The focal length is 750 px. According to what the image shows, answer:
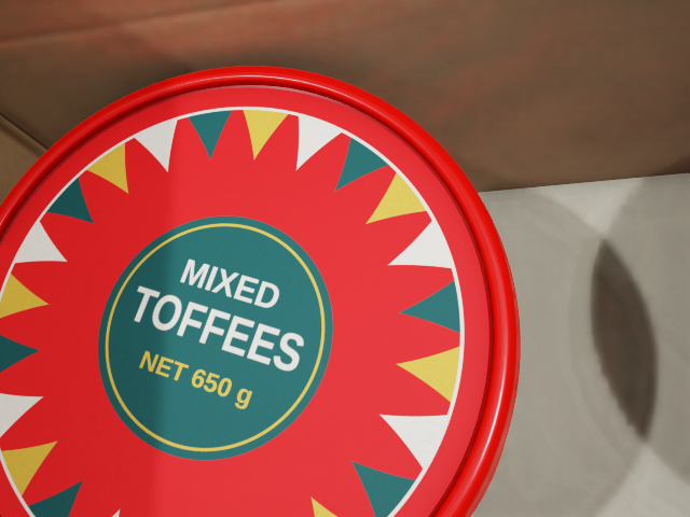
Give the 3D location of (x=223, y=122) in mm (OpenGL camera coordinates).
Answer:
(-53, 60, -330)

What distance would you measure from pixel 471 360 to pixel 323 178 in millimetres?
97

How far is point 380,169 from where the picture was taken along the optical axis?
0.309 meters

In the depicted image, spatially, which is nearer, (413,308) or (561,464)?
(413,308)

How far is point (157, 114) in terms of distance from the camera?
0.338 meters

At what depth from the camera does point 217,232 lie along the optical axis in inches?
12.45

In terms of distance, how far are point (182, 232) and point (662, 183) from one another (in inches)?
12.67

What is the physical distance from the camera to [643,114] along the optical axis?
15.96 inches

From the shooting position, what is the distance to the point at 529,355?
0.465 metres

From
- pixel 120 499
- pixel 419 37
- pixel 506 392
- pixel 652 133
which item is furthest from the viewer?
pixel 652 133

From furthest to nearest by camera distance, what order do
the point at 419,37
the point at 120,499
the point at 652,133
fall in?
the point at 652,133 > the point at 419,37 > the point at 120,499

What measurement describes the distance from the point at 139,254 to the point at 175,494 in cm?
10.0

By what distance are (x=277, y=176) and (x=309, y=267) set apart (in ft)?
0.143

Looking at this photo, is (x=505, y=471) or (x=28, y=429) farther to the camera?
(x=505, y=471)

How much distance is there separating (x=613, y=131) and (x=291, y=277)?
0.741 ft

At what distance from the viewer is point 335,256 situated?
302 millimetres

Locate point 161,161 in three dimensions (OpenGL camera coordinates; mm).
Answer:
(-81, 43, -331)

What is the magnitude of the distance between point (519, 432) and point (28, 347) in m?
0.282

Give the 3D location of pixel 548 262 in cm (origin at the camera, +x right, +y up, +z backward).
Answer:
(13.0, -0.2, -48.2)

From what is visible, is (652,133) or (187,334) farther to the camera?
(652,133)

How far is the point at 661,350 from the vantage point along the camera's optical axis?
45.1cm

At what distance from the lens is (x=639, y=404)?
44.4 cm

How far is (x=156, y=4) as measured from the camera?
11.93 inches
